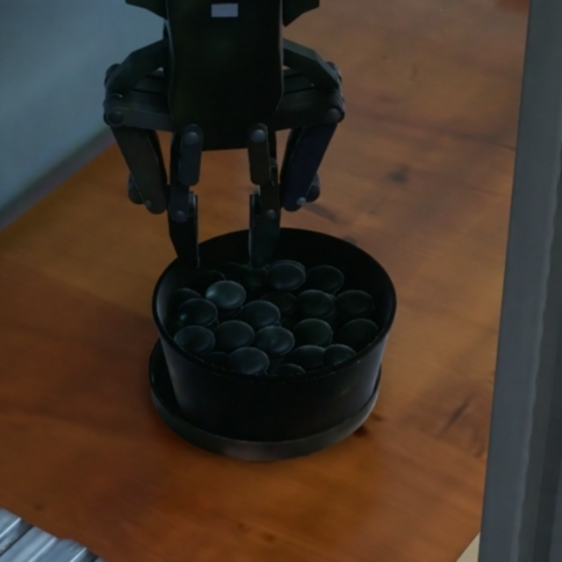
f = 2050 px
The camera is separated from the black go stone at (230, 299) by 107.1 cm.
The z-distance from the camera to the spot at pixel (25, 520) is 101.7 cm.
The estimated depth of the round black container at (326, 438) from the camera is 105.2 cm.
